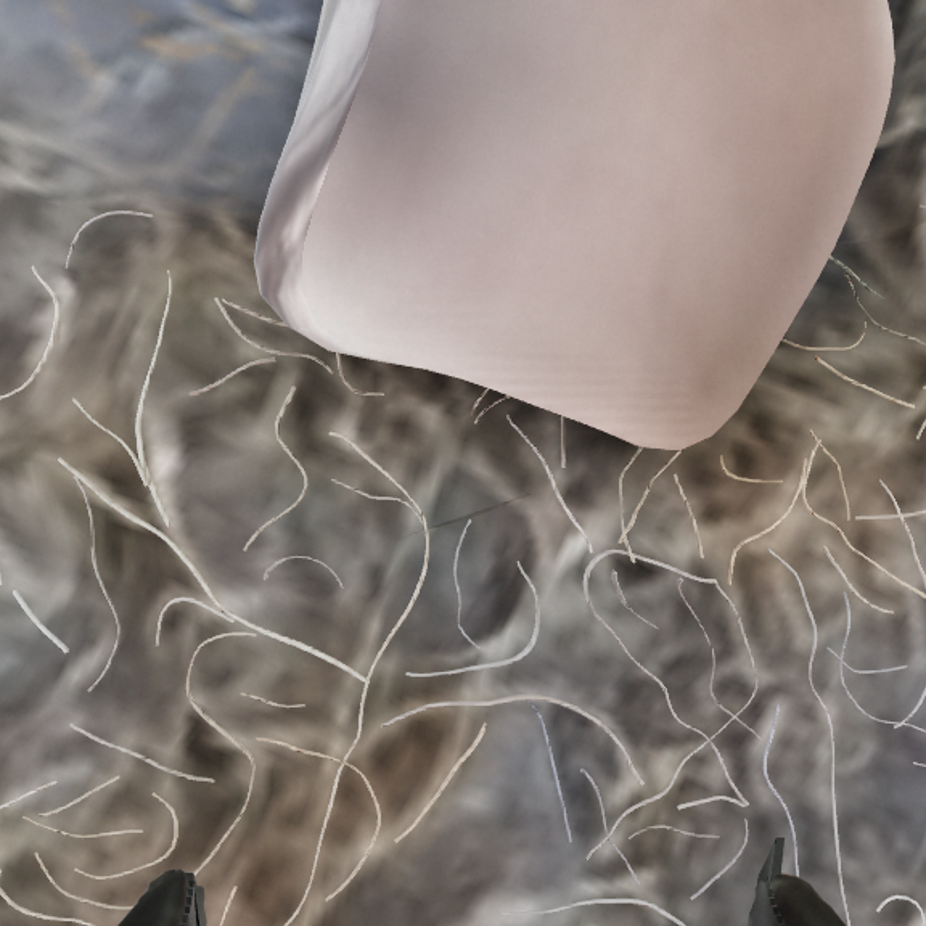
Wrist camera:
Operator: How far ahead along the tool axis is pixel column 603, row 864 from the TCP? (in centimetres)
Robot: Approx. 10.9cm.
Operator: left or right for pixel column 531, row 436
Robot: Right, no doubt.
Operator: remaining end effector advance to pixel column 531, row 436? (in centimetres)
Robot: Roughly 14.9cm ahead of the tips.
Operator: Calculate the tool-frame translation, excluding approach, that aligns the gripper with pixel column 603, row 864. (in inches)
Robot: The gripper should go 1.3in right and 5.0in down.
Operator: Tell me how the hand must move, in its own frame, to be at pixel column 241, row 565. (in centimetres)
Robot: The gripper should go 5.7cm left, 4.8cm down and 12.7cm forward.
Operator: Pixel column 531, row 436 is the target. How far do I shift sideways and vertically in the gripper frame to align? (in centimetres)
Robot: Go 1.2cm right and 2.4cm down.
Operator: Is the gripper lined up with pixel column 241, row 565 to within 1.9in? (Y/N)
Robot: N
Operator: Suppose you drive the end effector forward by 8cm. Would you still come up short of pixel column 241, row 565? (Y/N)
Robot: Y
